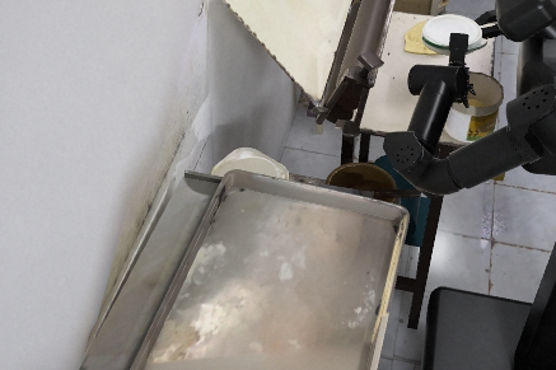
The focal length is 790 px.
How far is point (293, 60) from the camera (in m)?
2.266
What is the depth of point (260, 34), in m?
2.186
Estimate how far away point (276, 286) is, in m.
1.746
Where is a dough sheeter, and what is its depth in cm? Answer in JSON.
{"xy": [354, 56], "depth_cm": 227.9}
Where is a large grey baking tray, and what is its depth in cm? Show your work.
Location: (289, 261)
Edges: (170, 285), (385, 332)
Size in the image = √((385 - 170)² + (332 - 285)²) = 220 px
Real size ≈ 47.2 cm
Distance = focal length × real size / size in the image = 790 × 47.2 / 220 = 169.5 cm
